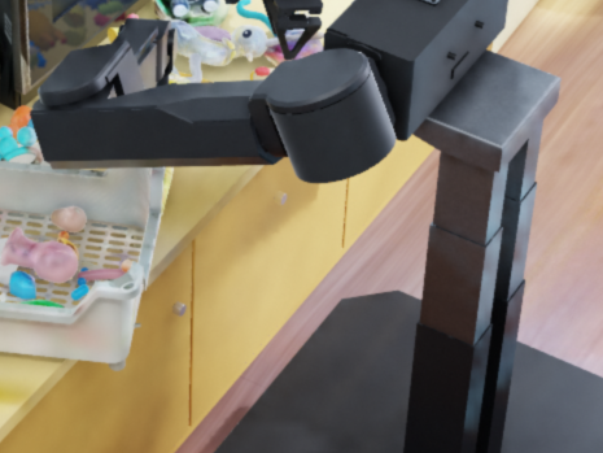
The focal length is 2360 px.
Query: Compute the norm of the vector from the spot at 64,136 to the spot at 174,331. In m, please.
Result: 0.61 meters.
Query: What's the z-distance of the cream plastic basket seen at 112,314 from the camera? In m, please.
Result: 2.92 meters.
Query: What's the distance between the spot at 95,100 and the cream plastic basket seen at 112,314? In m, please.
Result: 0.30 meters.
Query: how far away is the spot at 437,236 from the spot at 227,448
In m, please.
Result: 0.57 meters.
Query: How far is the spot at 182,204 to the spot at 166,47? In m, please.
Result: 0.25 meters.
